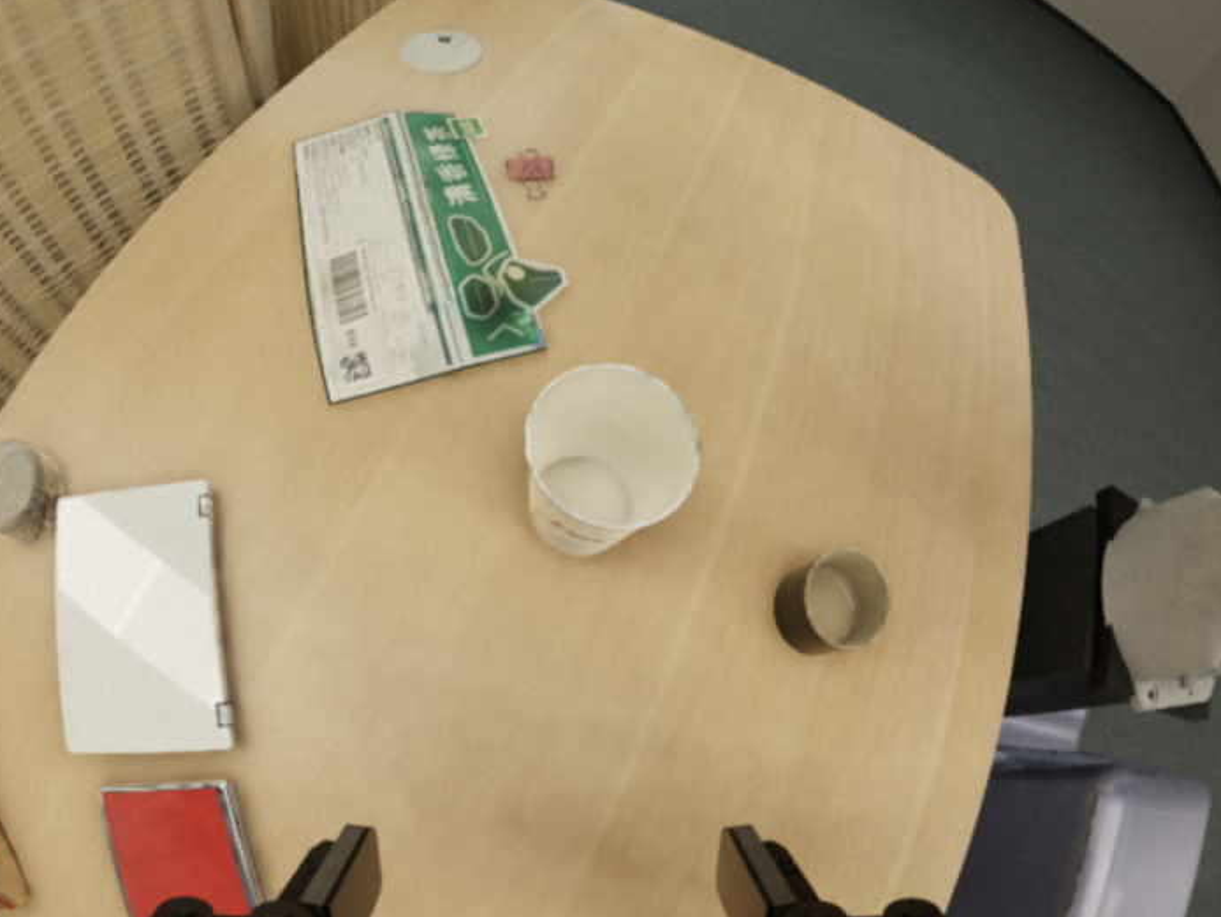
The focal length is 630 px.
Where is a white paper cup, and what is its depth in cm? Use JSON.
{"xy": [604, 426], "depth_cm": 31.2}
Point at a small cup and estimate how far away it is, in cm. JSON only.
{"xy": [810, 622], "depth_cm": 28.4}
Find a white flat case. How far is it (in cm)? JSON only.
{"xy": [127, 676], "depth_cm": 24.7}
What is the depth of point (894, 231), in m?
0.474
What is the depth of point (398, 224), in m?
0.396
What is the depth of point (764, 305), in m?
0.415
